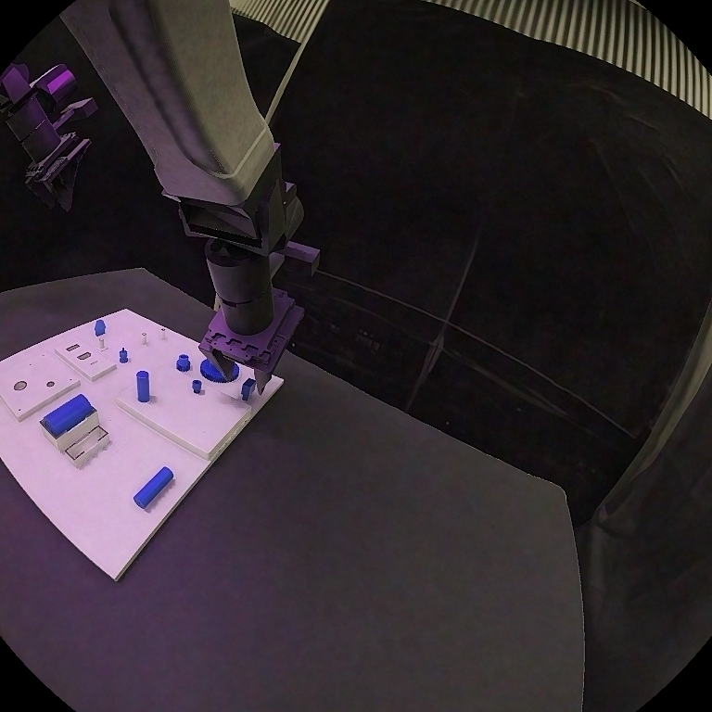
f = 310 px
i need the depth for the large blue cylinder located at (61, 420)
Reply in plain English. Around 216 millimeters.
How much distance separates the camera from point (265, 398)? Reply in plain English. 437 millimeters, roughly.
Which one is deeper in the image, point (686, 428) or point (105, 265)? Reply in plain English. Point (105, 265), I'd say.
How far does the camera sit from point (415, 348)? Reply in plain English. Approximately 991 millimeters.
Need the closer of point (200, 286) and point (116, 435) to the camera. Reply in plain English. That would be point (116, 435).
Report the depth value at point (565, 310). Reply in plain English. The depth is 763 millimeters.
